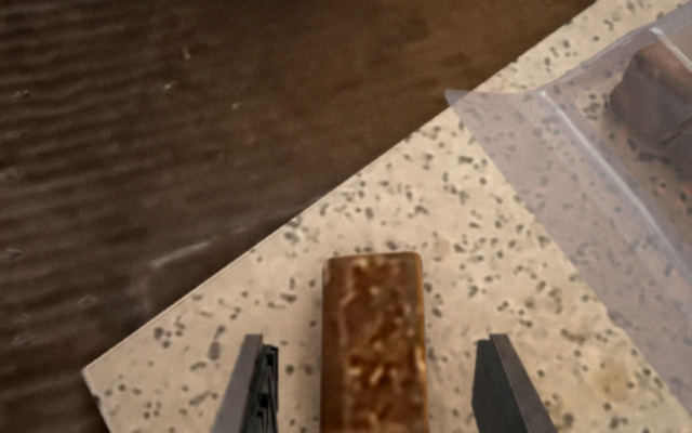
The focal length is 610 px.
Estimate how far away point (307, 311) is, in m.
0.199
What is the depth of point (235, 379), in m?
0.124
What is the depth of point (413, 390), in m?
0.163
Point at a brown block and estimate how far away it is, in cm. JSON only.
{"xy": [368, 352], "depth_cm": 16.8}
